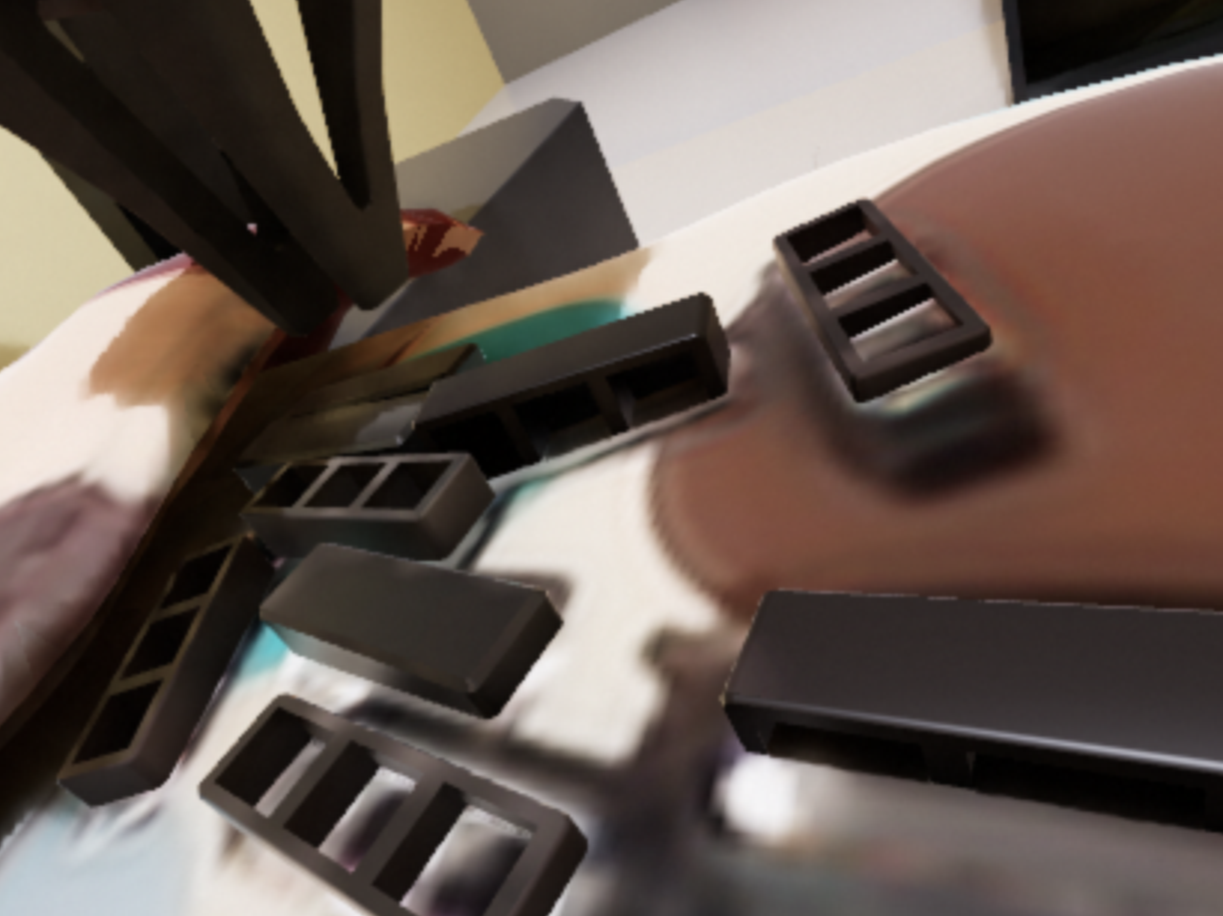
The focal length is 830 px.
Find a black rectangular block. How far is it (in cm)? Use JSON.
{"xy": [261, 744], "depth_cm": 9.0}
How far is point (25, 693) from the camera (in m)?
0.115
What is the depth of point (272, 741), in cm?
9.1
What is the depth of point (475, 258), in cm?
67.3
